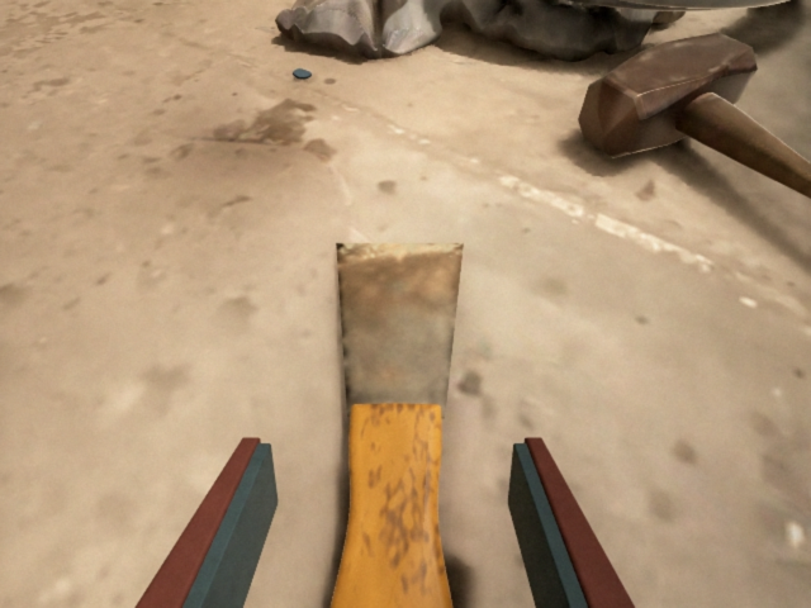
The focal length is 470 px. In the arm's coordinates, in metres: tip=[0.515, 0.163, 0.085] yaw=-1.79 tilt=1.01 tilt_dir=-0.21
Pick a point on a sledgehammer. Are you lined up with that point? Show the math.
Sledgehammer: at (714, 70)
Where the gripper would land if it went straight down: (395, 484)
Gap right in the picture ≈ 0.163 m
Gap up in the picture ≈ 0.202 m
Picture right, in the arm's axes = (cos(yaw), sin(yaw)) = (cos(-1.79), sin(-1.79)) = (-0.217, -0.976)
Picture up, in the arm's axes = (-sin(yaw), cos(yaw)) = (0.976, -0.217)
Move = gap right × picture right + gap up × picture up = 0.163 × (-0.217, -0.976) + 0.202 × (0.976, -0.217) = (0.162, -0.203) m
New position = tip + move = (0.515, 0.163) + (0.162, -0.203) = (0.677, -0.040) m
Length of the move = √(0.162² + (-0.203)²) = 0.260 m
Lined up (within 0.02 m)? 0.260 ≥ 0.02, so no
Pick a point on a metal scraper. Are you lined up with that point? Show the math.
Metal scraper: at (387, 324)
Where the gripper would land if it went straight down: (395, 484)
Gap right in the picture ≈ -0.005 m
Gap up in the picture ≈ 0.067 m
Picture right, in the arm's axes = (cos(yaw), sin(yaw)) = (cos(-1.79), sin(-1.79)) = (-0.217, -0.976)
Picture up, in the arm's axes = (-sin(yaw), cos(yaw)) = (0.976, -0.217)
Move = gap right × picture right + gap up × picture up = -0.005 × (-0.217, -0.976) + 0.067 × (0.976, -0.217) = (0.066, -0.010) m
New position = tip + move = (0.515, 0.163) + (0.066, -0.010) = (0.581, 0.153) m
Length of the move = √(0.066² + (-0.010)²) = 0.067 m
Lined up (within 0.02 m)? 0.067 ≥ 0.02, so no
